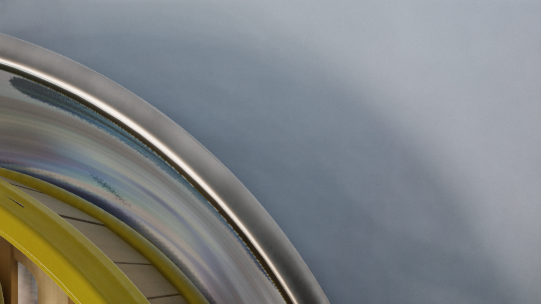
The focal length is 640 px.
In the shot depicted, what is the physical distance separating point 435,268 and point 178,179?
91 mm

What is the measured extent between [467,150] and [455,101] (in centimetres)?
1.7

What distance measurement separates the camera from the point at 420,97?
0.219 meters

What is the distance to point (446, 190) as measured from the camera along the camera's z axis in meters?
0.215

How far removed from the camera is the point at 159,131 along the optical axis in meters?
0.150

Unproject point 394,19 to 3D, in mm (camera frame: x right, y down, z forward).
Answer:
(43, -46, 224)

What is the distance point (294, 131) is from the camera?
0.727ft

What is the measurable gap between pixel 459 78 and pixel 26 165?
15.0 cm

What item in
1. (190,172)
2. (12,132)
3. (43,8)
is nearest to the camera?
(190,172)

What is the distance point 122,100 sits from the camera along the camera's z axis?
0.497ft

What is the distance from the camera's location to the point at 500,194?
21.3 cm

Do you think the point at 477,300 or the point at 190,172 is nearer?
the point at 190,172

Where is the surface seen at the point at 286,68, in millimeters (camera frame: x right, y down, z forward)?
(6, -29, 225)

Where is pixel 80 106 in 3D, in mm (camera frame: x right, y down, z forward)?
(-48, -12, 162)

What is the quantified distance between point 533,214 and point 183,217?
0.114 metres

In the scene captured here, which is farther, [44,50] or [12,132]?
[12,132]

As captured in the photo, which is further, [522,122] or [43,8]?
[43,8]

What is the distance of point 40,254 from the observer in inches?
4.54

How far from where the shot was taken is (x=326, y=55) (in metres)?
0.224

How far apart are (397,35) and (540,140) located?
5.9cm

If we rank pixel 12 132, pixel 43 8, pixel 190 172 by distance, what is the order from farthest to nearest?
pixel 43 8 → pixel 12 132 → pixel 190 172

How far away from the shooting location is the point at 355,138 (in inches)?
8.64
